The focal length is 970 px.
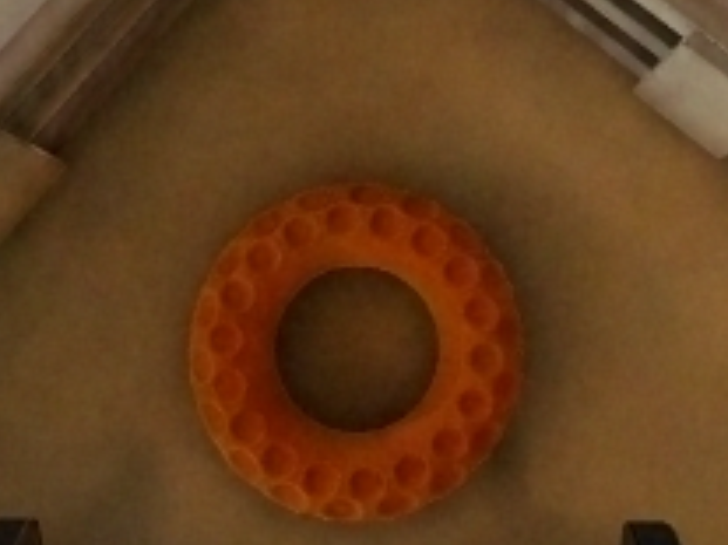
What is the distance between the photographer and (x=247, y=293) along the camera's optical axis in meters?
0.255

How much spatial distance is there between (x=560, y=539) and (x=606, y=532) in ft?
0.041

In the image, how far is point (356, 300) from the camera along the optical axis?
275 mm

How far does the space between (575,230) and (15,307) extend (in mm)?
159

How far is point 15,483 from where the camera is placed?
276 millimetres

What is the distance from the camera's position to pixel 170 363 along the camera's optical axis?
27.6cm

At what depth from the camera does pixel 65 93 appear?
25.6cm

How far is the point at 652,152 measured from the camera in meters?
0.275

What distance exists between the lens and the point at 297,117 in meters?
0.278

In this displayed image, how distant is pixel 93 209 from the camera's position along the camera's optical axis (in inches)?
10.98

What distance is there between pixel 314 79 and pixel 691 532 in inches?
6.44

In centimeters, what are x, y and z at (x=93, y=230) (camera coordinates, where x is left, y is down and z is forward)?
(7.7, -1.3, 27.9)

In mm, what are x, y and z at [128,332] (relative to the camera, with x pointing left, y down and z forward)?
(66, 16, 277)
